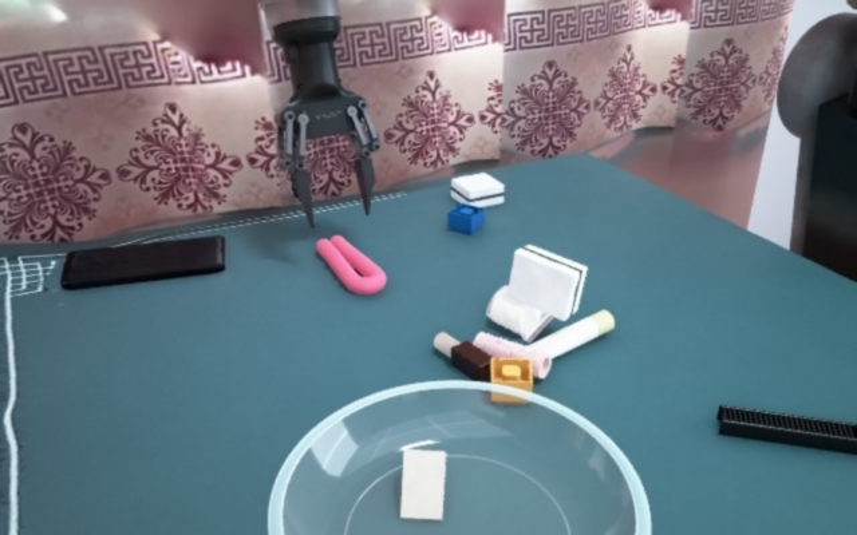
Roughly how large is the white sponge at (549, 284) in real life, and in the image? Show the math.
Actual size ≈ 6.4 cm
Edge pixels: (511, 269), (580, 296)
Size in the image = √((580 - 511)² + (296 - 269)²) = 74 px
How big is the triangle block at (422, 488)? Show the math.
Actual size ≈ 4.3 cm
Edge pixels: (421, 518), (425, 450)
Size in the image = √((425 - 421)² + (518 - 450)²) = 68 px
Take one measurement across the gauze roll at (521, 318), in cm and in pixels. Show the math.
Actual size ≈ 5.5 cm
Edge pixels: (491, 297), (540, 331)
Size in the image = √((540 - 491)² + (331 - 297)²) = 60 px
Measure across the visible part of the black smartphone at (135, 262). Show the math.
Actual size ≈ 16.7 cm
Edge pixels: (61, 271), (226, 253)
Size in the image = √((226 - 61)² + (271 - 253)²) = 166 px
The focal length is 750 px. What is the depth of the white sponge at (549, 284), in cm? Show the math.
Depth = focal length · actual size / size in the image = 750 · 6.4 / 74 = 64.9 cm
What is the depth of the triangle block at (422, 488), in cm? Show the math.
Depth = focal length · actual size / size in the image = 750 · 4.3 / 68 = 47.4 cm
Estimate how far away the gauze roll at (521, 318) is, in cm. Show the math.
Depth = focal length · actual size / size in the image = 750 · 5.5 / 60 = 68.8 cm
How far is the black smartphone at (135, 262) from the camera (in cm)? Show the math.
Depth = focal length · actual size / size in the image = 750 · 16.7 / 166 = 75.5 cm
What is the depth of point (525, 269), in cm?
65.1
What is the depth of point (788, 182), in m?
2.075
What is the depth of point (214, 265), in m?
0.790
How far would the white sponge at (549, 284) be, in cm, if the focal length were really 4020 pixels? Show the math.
Depth = focal length · actual size / size in the image = 4020 · 6.4 / 74 = 347.7 cm
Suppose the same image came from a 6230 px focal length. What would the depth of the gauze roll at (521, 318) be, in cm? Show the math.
Depth = focal length · actual size / size in the image = 6230 · 5.5 / 60 = 571.1 cm
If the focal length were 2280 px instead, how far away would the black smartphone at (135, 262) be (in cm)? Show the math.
Depth = focal length · actual size / size in the image = 2280 · 16.7 / 166 = 229.4 cm
